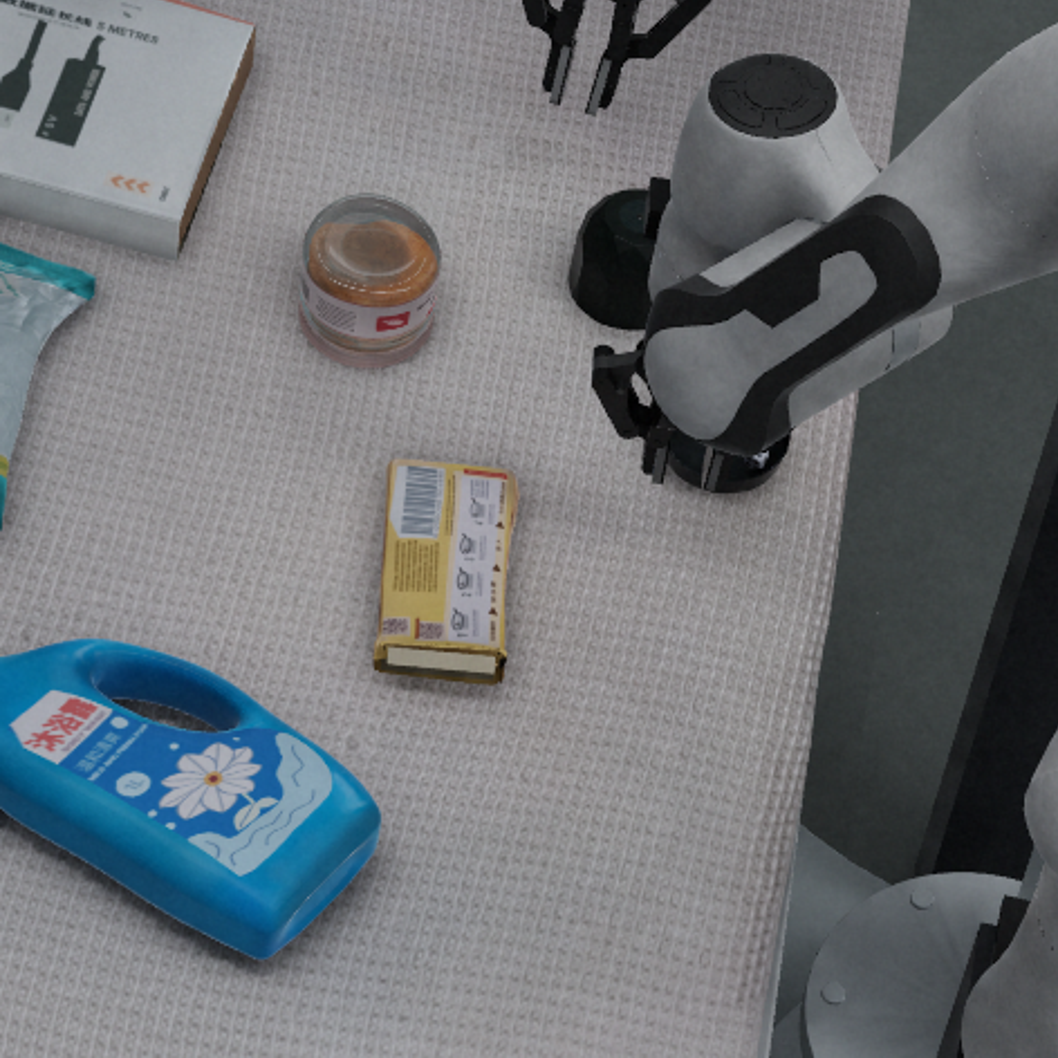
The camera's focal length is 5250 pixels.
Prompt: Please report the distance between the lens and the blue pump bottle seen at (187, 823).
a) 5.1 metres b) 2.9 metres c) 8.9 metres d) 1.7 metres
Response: b) 2.9 metres

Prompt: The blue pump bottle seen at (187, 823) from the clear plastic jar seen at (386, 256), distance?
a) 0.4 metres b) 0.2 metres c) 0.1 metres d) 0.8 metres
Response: a) 0.4 metres

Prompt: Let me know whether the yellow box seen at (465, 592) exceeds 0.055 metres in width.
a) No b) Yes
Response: b) Yes

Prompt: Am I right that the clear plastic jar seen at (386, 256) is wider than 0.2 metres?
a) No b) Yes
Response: a) No

